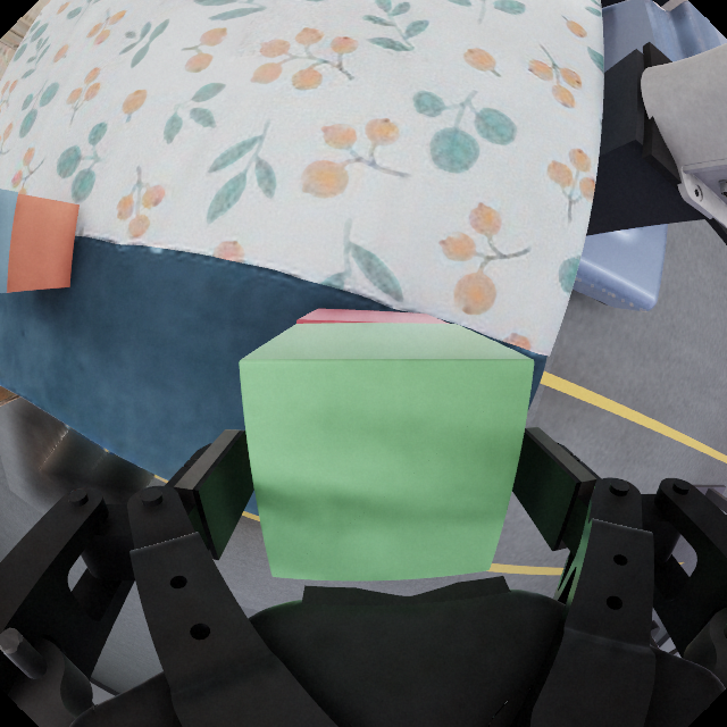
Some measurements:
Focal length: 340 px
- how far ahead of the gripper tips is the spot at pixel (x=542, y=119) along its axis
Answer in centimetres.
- 11.3 cm
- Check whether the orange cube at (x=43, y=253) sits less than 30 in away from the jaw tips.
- Yep
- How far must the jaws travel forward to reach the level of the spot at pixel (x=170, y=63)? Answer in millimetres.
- 112 mm
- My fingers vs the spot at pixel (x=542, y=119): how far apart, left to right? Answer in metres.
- 0.126 m to the right
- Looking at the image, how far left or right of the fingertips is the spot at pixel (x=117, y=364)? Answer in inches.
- 7.9 in to the left
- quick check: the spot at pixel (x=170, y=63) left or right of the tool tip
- Left
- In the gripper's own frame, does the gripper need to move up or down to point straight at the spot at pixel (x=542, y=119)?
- Up
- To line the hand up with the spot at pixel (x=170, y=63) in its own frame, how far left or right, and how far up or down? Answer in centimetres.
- 16.3 cm to the left, 25.4 cm up
